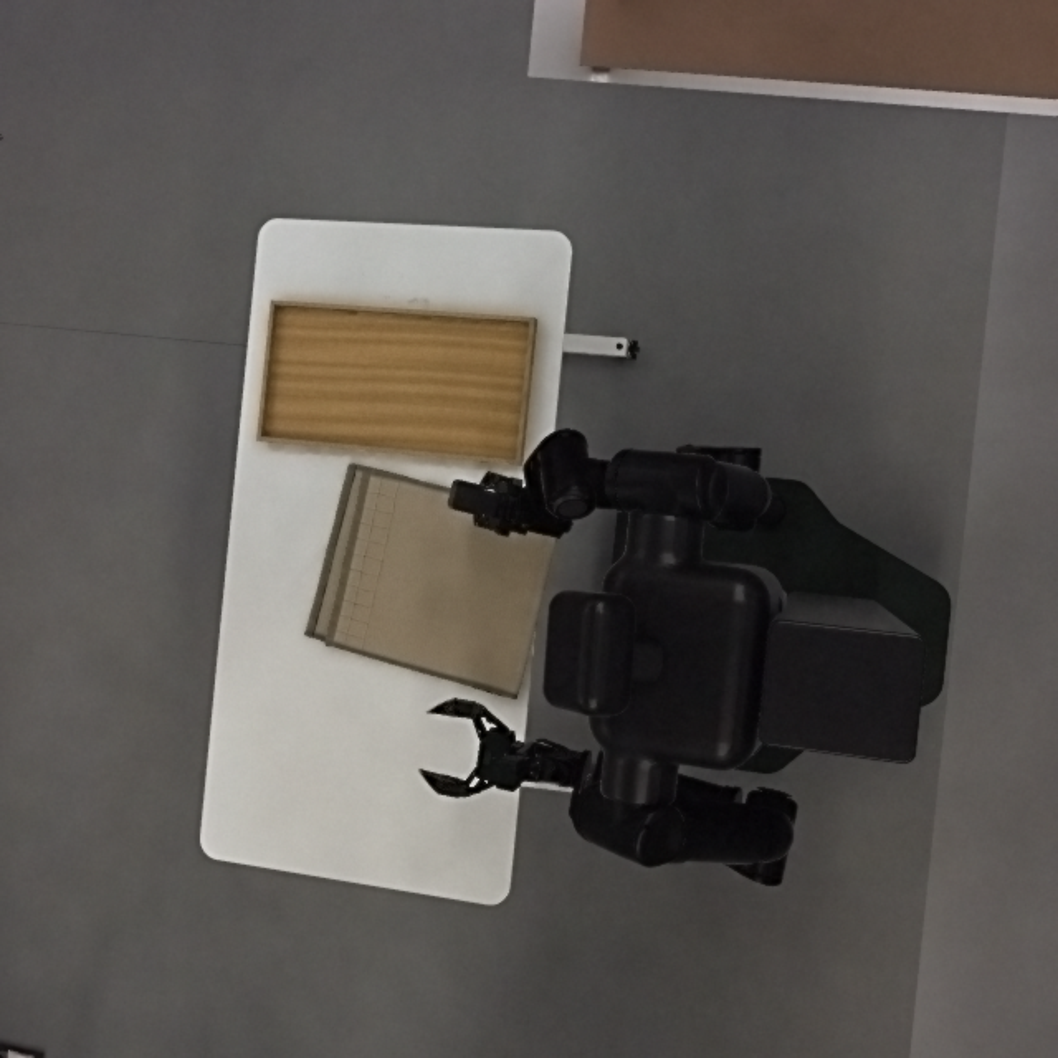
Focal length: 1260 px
The distance from the camera to the wooden tray at (410, 387) is 2.28 m.
Looking through the camera, the beige towel at (387, 599) is about 2.28 m away.
The physical width of the wooden tray at (410, 387) comes out to 0.24 m.
